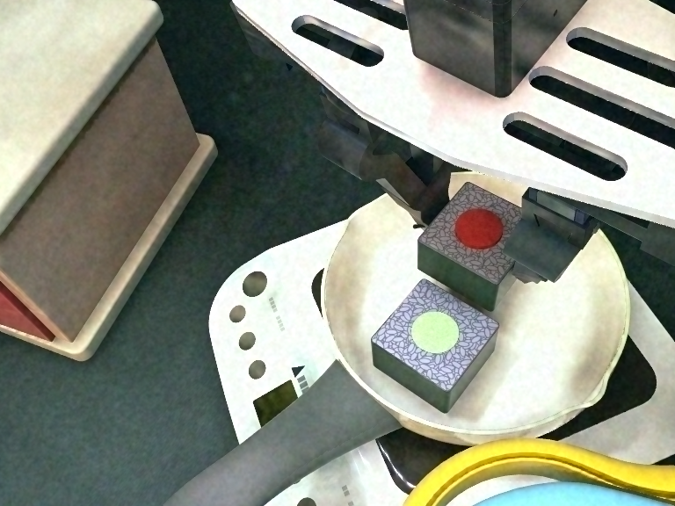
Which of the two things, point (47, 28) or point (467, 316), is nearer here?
point (467, 316)

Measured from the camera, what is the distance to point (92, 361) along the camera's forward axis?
0.355m

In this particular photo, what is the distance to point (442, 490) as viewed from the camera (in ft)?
0.602

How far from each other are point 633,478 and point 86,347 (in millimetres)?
263

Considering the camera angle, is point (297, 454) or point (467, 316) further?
point (467, 316)

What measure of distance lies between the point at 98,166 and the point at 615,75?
0.242m

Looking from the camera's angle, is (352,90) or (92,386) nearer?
(352,90)

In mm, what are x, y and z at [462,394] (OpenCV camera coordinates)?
(50, 57, 282)

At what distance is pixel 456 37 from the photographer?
6.48 inches

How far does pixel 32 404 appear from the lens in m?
0.346

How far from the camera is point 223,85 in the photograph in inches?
17.97

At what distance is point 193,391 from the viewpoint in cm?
34.0

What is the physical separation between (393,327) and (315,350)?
0.145ft

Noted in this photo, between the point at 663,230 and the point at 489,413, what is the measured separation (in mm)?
132

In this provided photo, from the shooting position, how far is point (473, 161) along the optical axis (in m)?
0.169

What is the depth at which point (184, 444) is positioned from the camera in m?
0.325

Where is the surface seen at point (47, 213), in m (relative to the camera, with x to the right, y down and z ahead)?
(-0.126, -0.017, 0.309)

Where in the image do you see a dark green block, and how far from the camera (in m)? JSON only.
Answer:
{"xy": [424, 343], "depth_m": 0.272}
